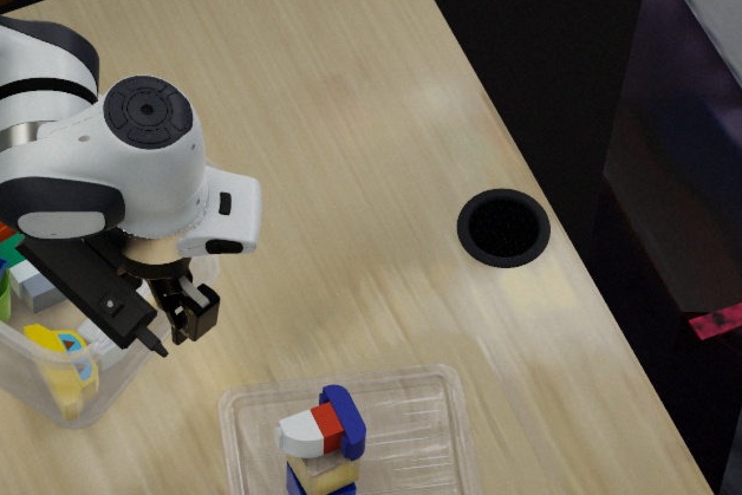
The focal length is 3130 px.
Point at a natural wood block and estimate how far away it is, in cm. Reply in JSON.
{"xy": [310, 470], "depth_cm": 278.7}
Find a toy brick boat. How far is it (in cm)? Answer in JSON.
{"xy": [344, 412], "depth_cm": 278.3}
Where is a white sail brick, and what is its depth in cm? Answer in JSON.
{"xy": [307, 440], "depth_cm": 276.7}
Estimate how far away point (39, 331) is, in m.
2.942
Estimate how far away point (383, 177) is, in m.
3.084
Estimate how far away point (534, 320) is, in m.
2.999
